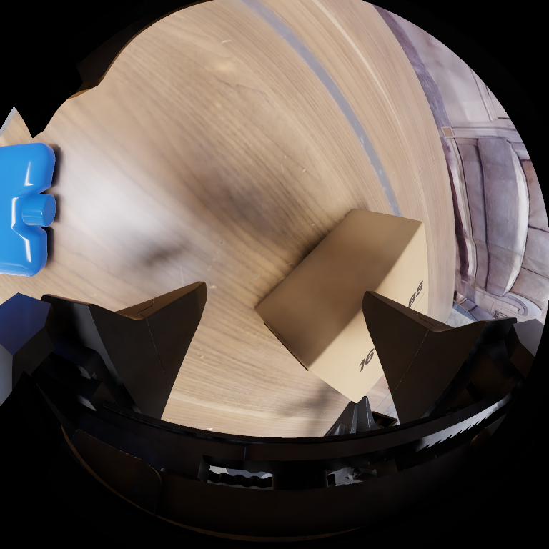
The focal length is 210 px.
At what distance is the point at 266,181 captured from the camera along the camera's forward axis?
16.3 cm

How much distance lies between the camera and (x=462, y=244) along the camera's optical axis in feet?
1.643

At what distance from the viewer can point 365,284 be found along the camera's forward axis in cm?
14.6

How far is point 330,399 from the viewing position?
364mm

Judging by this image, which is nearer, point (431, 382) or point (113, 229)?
point (431, 382)

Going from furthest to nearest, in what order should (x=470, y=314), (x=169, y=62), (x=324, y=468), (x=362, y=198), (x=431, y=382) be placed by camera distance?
(x=470, y=314) → (x=362, y=198) → (x=169, y=62) → (x=431, y=382) → (x=324, y=468)

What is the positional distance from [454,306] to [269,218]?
1053 mm

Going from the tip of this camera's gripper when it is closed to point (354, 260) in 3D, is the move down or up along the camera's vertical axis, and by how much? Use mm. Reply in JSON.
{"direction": "up", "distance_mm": 23}

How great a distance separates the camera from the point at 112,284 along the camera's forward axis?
0.128 meters

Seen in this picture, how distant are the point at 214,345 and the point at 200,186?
5.56 inches

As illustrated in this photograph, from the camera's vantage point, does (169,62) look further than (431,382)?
Yes

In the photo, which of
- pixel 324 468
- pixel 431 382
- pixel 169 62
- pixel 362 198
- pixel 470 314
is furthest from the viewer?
pixel 470 314

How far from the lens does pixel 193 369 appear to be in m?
0.188

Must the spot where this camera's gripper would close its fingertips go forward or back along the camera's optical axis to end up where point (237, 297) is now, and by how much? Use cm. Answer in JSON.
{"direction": "forward", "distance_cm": 7.4}

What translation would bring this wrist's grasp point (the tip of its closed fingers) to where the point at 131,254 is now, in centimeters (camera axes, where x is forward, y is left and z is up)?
(1.8, 10.9, 2.6)

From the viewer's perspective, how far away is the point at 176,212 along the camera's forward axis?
13.8cm

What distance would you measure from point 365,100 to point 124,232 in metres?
0.285

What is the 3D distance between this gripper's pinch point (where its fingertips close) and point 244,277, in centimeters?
7.9

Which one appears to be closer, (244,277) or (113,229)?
(113,229)

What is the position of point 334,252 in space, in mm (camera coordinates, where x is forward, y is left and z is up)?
(187, -54, 20)

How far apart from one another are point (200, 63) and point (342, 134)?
153 millimetres

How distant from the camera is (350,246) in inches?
7.09

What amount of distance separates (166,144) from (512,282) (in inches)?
35.39

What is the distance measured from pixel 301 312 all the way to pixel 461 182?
0.519 meters

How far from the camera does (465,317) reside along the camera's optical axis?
2.398 feet

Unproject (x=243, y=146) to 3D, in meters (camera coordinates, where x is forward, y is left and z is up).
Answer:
(0.144, 0.024, 0.099)

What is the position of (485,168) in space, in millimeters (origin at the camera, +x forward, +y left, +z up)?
(254, -448, 226)
